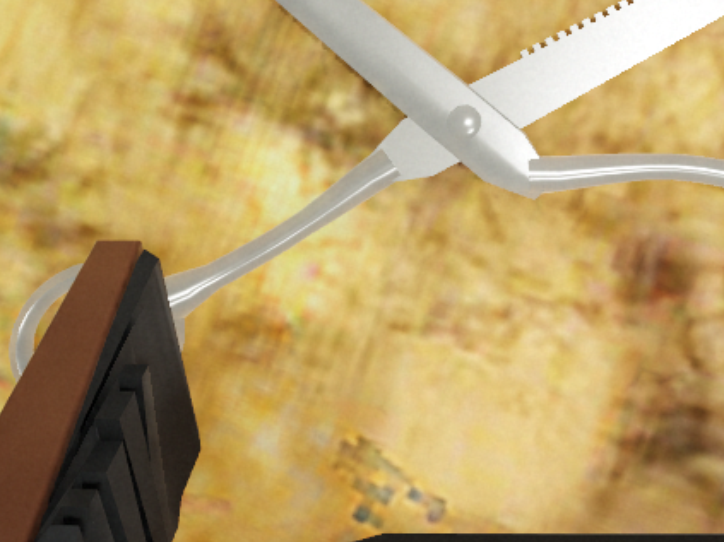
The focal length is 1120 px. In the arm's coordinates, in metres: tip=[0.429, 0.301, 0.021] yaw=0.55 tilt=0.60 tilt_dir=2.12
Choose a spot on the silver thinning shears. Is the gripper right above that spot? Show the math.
Silver thinning shears: at (502, 158)
Spot straight below the gripper: (506, 292)
Offset right in the image ≈ -0.001 m
Offset up in the image ≈ 0.021 m
Image right, in the arm's axes = (cos(yaw), sin(yaw)) = (cos(0.55), sin(0.55)) = (0.853, 0.523)
Image up, in the arm's axes = (-sin(yaw), cos(yaw)) = (-0.523, 0.853)
Move = offset right * image right + offset up * image up = -0.001 * (0.853, 0.523) + 0.021 * (-0.523, 0.853) = (-0.012, 0.017) m
Goal = tip + move = (0.429, 0.301) + (-0.012, 0.017) = (0.417, 0.318) m
Length of the move = sqrt((-0.012)^2 + 0.017^2) = 0.021 m
Lined up (within 0.02 m)? 0.021 >= 0.02, so no
